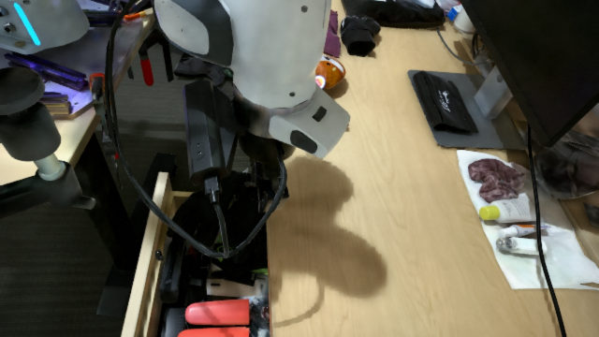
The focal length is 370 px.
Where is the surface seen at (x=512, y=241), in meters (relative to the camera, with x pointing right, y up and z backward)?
(0.352, -0.120, -0.615)

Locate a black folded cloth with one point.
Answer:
[360,41]

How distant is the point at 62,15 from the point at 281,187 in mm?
581

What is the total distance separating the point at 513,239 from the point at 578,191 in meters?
0.209

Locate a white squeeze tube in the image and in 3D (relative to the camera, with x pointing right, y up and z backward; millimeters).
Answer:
(525, 206), at (410, -69, -675)

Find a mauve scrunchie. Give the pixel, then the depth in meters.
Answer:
(492,166), 0.715 meters

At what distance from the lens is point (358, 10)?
3.330 feet

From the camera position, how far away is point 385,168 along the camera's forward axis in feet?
2.305

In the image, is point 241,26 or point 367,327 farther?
point 367,327

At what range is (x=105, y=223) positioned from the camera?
94.6 centimetres

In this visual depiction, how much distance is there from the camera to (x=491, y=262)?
609 millimetres

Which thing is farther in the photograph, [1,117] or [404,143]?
[404,143]

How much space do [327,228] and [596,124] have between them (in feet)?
2.426

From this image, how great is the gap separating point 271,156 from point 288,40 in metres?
0.162

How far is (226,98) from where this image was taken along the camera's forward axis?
1.418ft

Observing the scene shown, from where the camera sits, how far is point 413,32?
3.386 feet

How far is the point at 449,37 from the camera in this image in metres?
1.043

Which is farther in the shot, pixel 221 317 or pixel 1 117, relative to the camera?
pixel 221 317

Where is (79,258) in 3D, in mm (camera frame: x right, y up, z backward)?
(-750, -307, -1266)

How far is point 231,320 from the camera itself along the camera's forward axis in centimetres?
63.7

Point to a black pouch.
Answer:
(433,98)
